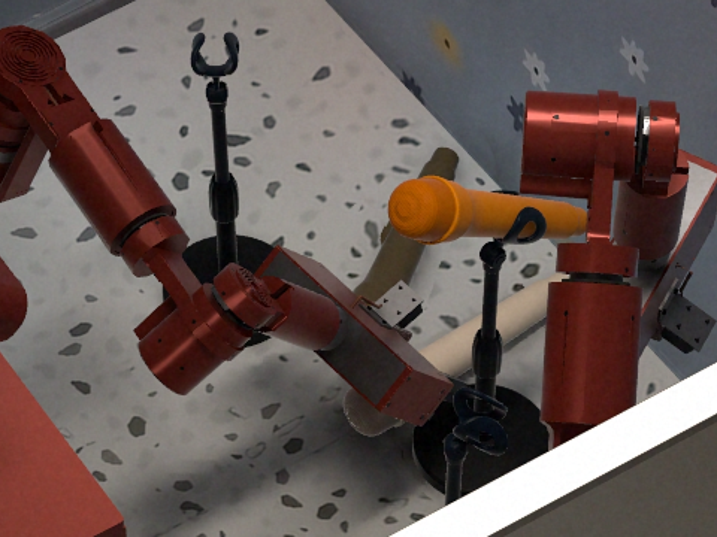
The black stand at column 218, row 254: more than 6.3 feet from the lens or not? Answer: yes
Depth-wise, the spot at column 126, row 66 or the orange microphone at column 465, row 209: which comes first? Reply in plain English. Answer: the orange microphone at column 465, row 209
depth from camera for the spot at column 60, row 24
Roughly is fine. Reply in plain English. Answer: I'd estimate 11 feet.
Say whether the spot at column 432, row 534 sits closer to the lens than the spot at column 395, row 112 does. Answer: yes
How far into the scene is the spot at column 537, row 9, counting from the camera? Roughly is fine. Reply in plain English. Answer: Its depth is about 10 feet.
